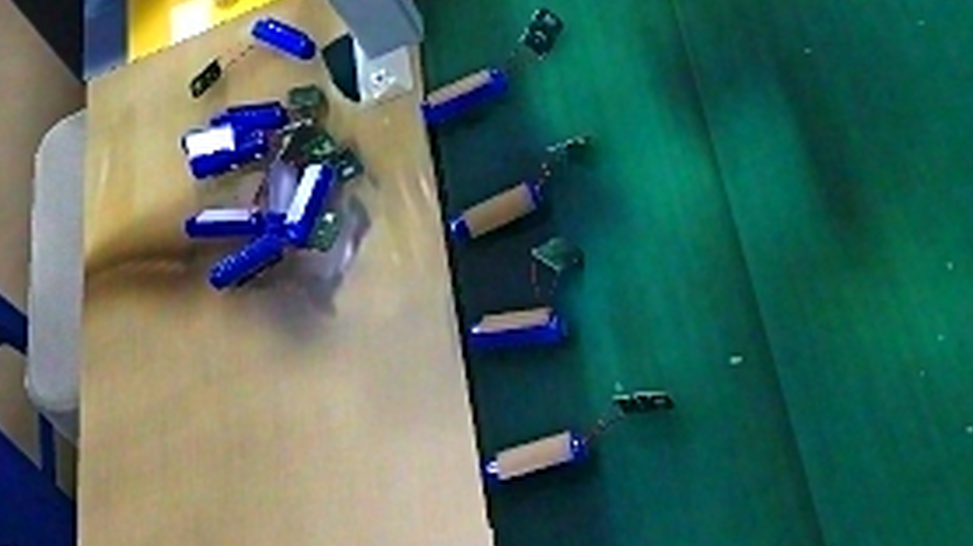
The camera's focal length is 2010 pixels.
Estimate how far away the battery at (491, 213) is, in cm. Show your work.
Actual size ≈ 6.7 cm
Opposite edges: (455, 230), (538, 192)
Size in pixels = √((538 − 455)² + (230 − 192)²) = 91 px
Depth = focal length × actual size ÷ size in pixels = 2010 × 6.7 ÷ 91 = 148.0 cm
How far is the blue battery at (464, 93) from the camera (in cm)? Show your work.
Actual size ≈ 6.7 cm
Opposite edges: (423, 112), (503, 76)
Size in pixels = √((503 − 423)² + (112 − 76)²) = 88 px
Depth = focal length × actual size ÷ size in pixels = 2010 × 6.7 ÷ 88 = 153.0 cm
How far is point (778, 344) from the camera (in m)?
1.303
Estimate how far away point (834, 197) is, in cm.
135.1
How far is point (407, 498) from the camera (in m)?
1.363
